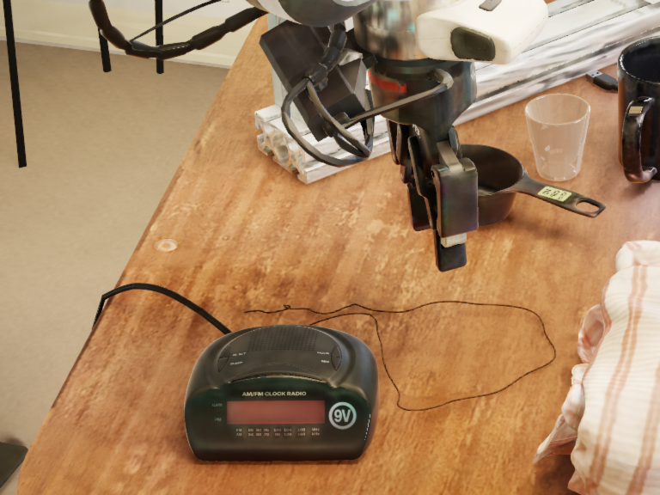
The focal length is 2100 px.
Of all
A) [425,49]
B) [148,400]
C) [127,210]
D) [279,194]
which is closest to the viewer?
[425,49]

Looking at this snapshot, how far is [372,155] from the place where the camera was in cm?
179.7

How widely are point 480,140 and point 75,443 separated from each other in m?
0.51

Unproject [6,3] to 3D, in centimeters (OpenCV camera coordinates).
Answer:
(-51.4, -38.7, 333.5)

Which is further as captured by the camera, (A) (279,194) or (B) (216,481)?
(A) (279,194)

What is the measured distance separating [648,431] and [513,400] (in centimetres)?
17.4

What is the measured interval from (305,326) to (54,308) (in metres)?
1.65

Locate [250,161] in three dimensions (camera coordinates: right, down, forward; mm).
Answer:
(-69, -75, 1813)

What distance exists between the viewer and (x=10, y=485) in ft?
9.06

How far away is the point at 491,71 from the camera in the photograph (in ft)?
6.04

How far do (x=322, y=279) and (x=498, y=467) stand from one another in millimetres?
274

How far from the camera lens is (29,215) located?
132.19 inches

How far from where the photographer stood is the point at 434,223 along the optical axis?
1.49 m

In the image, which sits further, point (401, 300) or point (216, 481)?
point (401, 300)

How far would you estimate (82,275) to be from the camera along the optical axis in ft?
10.47

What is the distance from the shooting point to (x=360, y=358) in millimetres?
1474

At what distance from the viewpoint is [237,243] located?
1.70m
